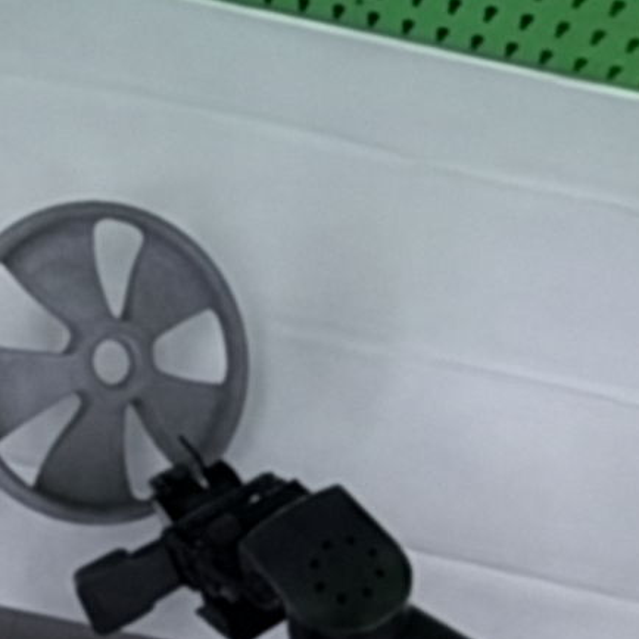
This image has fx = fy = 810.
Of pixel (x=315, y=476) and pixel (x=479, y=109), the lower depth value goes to pixel (x=315, y=476).
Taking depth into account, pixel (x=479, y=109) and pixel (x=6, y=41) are 25.8 inches apart.
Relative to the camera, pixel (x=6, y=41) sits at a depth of 42.9 inches.
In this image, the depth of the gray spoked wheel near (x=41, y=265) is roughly 27.9 inches.
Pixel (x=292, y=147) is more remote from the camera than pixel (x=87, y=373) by 15.9 inches.
